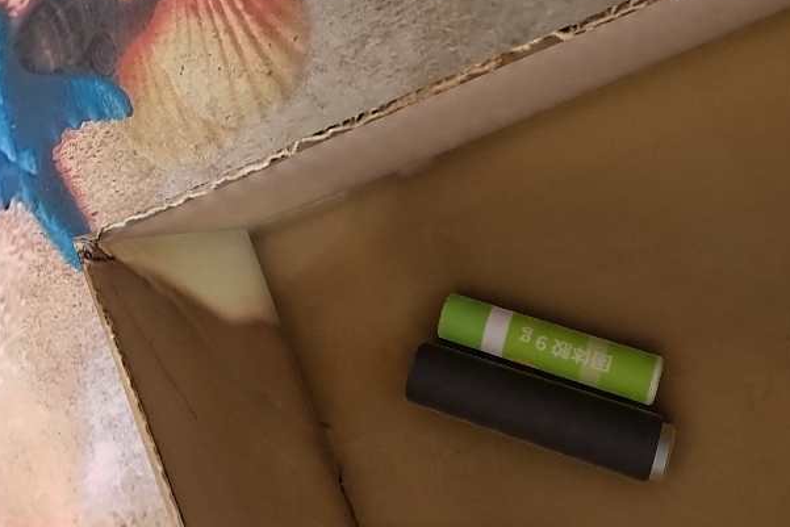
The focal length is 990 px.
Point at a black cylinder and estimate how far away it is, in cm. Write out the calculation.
Pixel: (547, 414)
Endpoints: (410, 368), (670, 455)
Apparent size = sqrt((670 - 410)^2 + (455 - 368)^2) = 274 px
True size ≈ 7.8 cm
Depth = focal length * true size / apparent size = 990 * 7.8 / 274 = 28.2 cm
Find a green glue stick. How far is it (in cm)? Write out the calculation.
Pixel: (551, 352)
Endpoints: (485, 326), (658, 382)
Apparent size = sqrt((658 - 485)^2 + (382 - 326)^2) = 182 px
True size ≈ 5.2 cm
Depth = focal length * true size / apparent size = 990 * 5.2 / 182 = 28.3 cm
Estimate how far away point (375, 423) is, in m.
0.338
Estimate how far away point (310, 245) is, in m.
0.346
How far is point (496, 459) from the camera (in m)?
0.322
